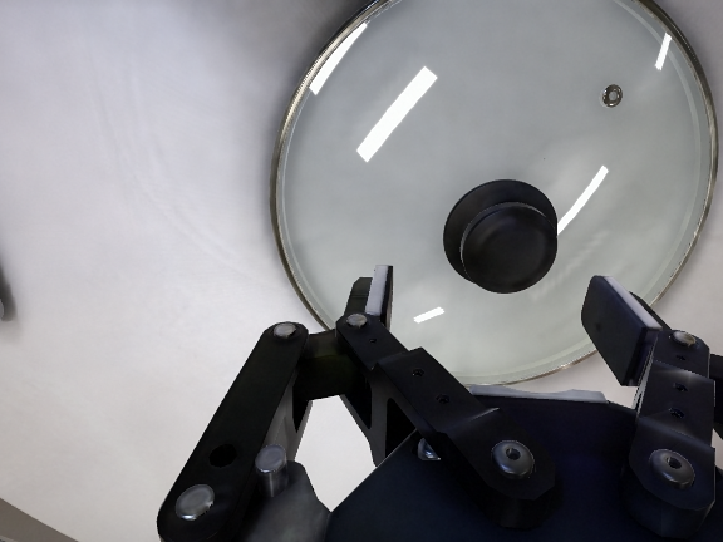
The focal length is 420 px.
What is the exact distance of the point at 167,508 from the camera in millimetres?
69

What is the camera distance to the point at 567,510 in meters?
0.066

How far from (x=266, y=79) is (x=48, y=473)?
36.5 centimetres

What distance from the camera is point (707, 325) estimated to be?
0.872 feet

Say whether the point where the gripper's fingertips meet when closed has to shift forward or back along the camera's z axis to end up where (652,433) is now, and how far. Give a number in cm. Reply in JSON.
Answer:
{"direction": "back", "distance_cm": 9.3}

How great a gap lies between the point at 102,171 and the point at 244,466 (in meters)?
0.229

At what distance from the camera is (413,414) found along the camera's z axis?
81 millimetres

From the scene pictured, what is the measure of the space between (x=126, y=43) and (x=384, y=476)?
0.777ft

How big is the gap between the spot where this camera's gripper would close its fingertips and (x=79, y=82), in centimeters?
22.4

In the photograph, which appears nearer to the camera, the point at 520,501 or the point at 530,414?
the point at 520,501

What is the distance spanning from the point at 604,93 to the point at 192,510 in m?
0.220

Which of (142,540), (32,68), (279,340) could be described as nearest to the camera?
(279,340)

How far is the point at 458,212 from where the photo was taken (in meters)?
0.206

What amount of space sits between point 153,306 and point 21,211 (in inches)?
3.43

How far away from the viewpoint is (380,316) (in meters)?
0.122

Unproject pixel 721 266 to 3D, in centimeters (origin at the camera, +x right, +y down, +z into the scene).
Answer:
(23.0, -0.3, 24.6)

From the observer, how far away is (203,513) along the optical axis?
68 millimetres

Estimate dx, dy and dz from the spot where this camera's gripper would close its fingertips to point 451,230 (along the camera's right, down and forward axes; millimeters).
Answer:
(-3, -25, 47)

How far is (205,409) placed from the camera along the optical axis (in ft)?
1.072

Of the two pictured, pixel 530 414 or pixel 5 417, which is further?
pixel 5 417

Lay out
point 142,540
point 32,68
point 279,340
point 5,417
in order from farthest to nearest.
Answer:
1. point 142,540
2. point 5,417
3. point 32,68
4. point 279,340

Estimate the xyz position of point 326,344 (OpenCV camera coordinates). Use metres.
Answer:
(-0.009, 0.020, 0.115)

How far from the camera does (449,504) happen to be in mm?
68

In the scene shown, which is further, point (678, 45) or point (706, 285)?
point (706, 285)

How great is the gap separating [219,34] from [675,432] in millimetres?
237

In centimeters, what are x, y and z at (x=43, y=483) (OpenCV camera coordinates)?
(-26.0, 17.6, 37.5)

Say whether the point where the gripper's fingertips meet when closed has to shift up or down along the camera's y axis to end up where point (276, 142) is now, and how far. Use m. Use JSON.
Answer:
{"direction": "up", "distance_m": 0.070}
